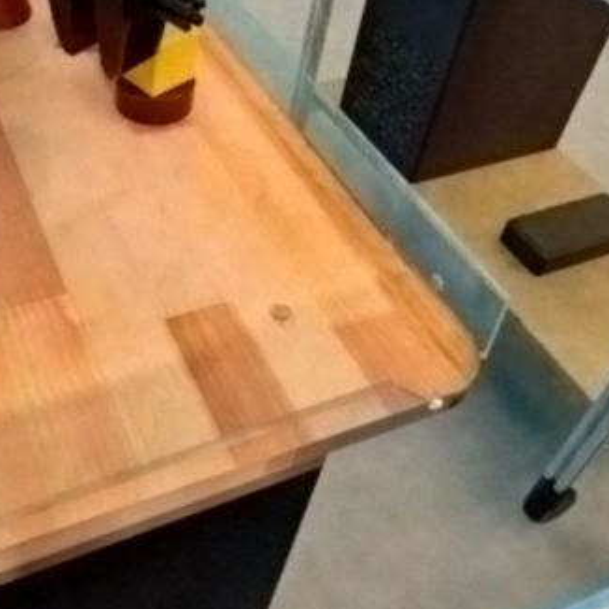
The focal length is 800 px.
The z-distance from the camera to the dark red cylinder located at <169, 111> is 37 centimetres.
The real-world distance between the spot at <531, 25> and the spot at <361, 374> is approximately 65 centimetres.
In this image, the depth of the spot at <568, 456> is roughly 83 centimetres.
Measured from the camera, the spot at <367, 266> is 34 centimetres away.
